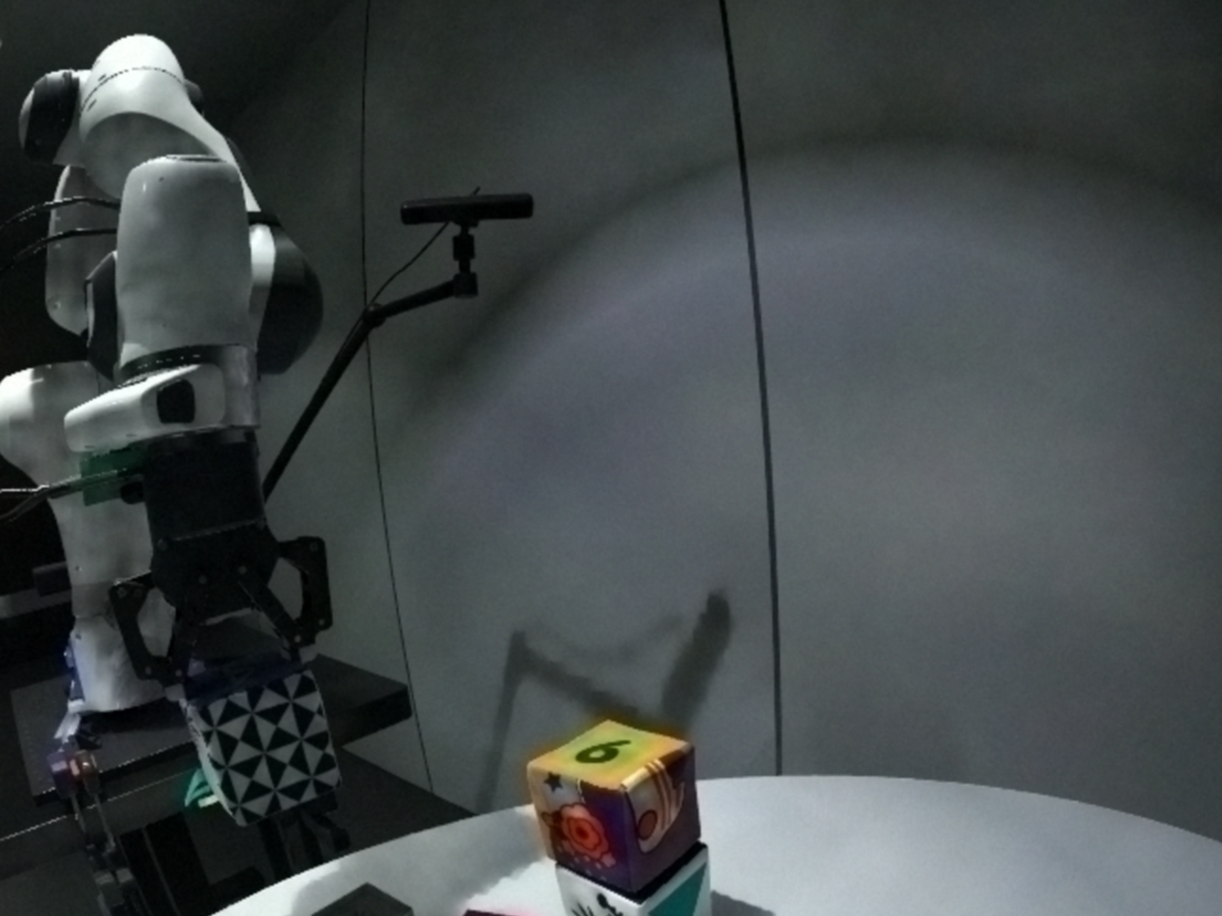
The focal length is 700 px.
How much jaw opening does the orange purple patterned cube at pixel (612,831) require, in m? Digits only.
0.103
